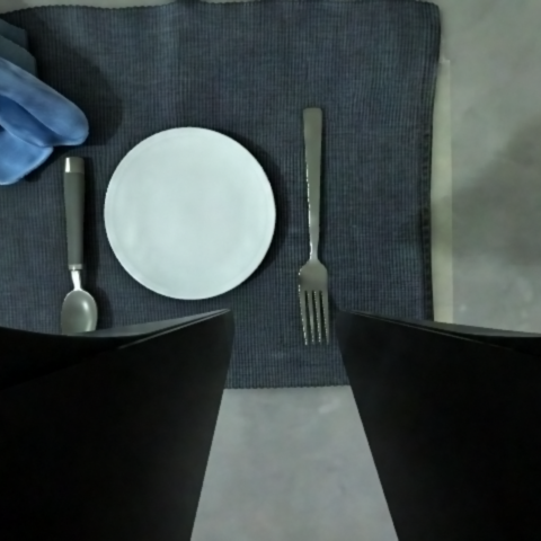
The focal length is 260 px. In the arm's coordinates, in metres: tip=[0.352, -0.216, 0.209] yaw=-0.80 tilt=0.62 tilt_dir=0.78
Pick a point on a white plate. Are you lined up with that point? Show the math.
White plate: at (171, 238)
Where the gripper would land if lowered vertically: (279, 287)
Offset right in the image ≈ -0.090 m
Offset up in the image ≈ 0.042 m
Image right, in the arm's axes = (cos(yaw), sin(yaw)) = (cos(-0.80), sin(-0.80)) = (0.697, -0.717)
Image up, in the arm's axes = (-sin(yaw), cos(yaw)) = (0.717, 0.697)
Move = offset right * image right + offset up * image up = -0.090 * (0.697, -0.717) + 0.042 * (0.717, 0.697) = (-0.033, 0.094) m
Target = tip + move = (0.352, -0.216) + (-0.033, 0.094) = (0.319, -0.122) m
Length of the move = sqrt((-0.033)^2 + 0.094^2) = 0.100 m
Lined up (within 0.02 m)? 0.100 >= 0.02, so no
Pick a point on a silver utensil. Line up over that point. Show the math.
Silver utensil: at (81, 320)
Where the gripper would land if lowered vertically: (279, 287)
Offset right in the image ≈ -0.174 m
Offset up in the image ≈ -0.029 m
Image right, in the arm's axes = (cos(yaw), sin(yaw)) = (cos(-0.80), sin(-0.80)) = (0.697, -0.717)
Image up, in the arm's axes = (-sin(yaw), cos(yaw)) = (0.717, 0.697)
Move = offset right * image right + offset up * image up = -0.174 * (0.697, -0.717) + (-0.029) * (0.717, 0.697) = (-0.142, 0.105) m
Target = tip + move = (0.352, -0.216) + (-0.142, 0.105) = (0.210, -0.111) m
Length of the move = sqrt((-0.142)^2 + 0.105^2) = 0.177 m
Lined up before moving (within 0.02 m)? 0.177 >= 0.02, so no
